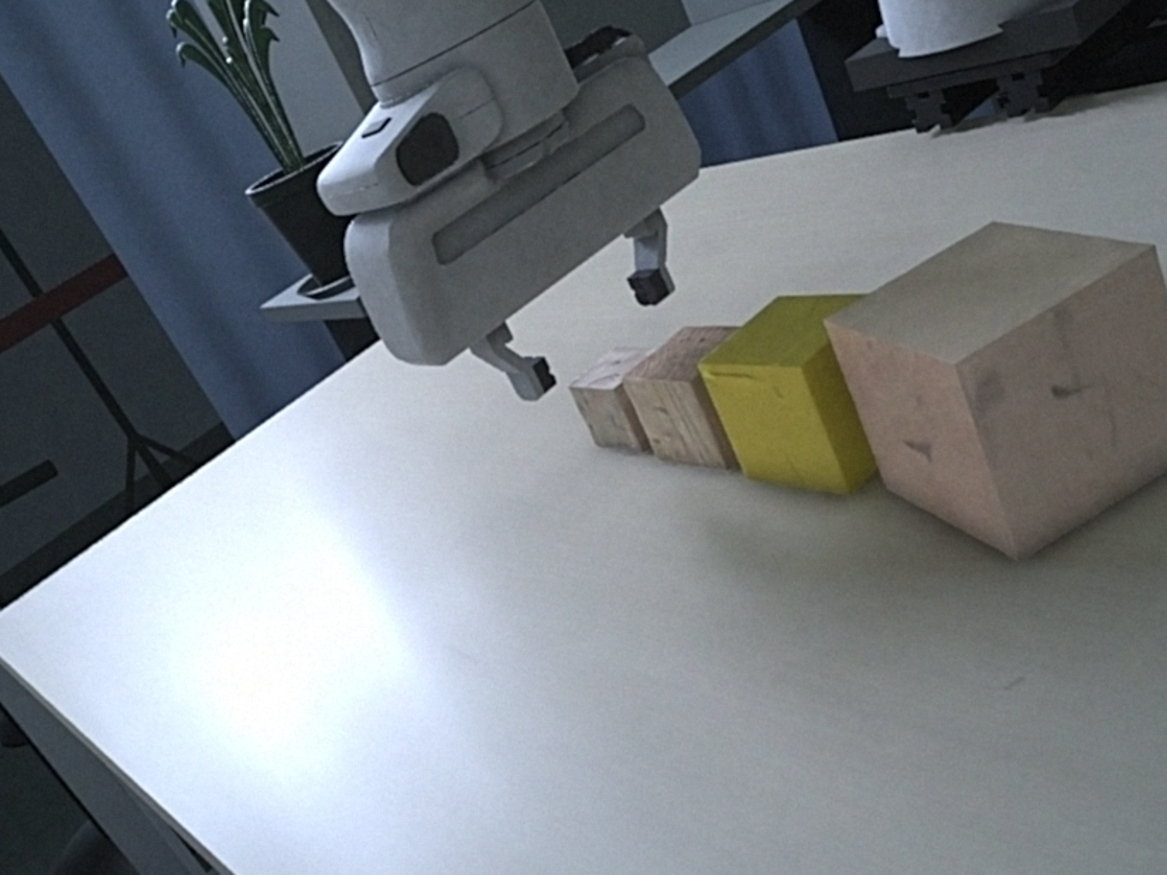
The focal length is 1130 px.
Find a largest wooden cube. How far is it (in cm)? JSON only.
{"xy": [1071, 345], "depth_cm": 36.9}
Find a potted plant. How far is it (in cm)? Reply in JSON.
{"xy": [286, 188], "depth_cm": 125.7}
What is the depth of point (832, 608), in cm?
41.3
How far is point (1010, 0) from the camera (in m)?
0.721
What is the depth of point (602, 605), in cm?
48.3
